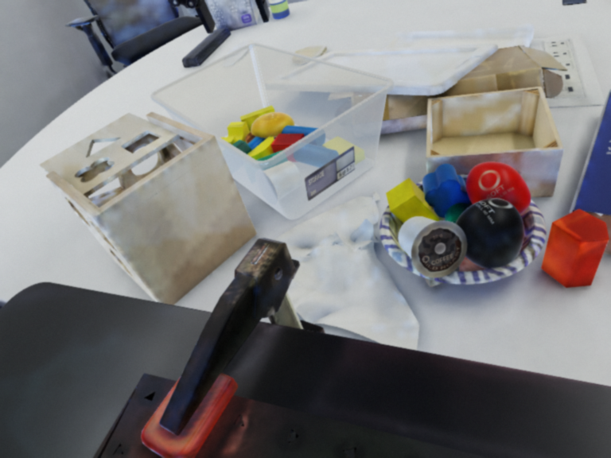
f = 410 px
Measured across, the wooden shape sorter box at column 144, row 230 comes to 16.6 centimetres.
The real-world width of the black toy at column 499, row 232 is close to 4.6 centimetres.
The maximum extent of the red block at column 570, row 255 is roughly 6.8 centimetres.
The depth of the red block at column 570, row 255 is 34.5 centimetres.
The camera is separated from the black toy at column 499, row 232 by 33.5 centimetres.
The vector from the red block at column 570, row 255 to the yellow oval toy at column 278, row 119 has a length of 43.7 centimetres.
Of the wooden shape sorter box at column 144, row 230 and the yellow oval toy at column 278, row 119, the one sitting further away is the yellow oval toy.
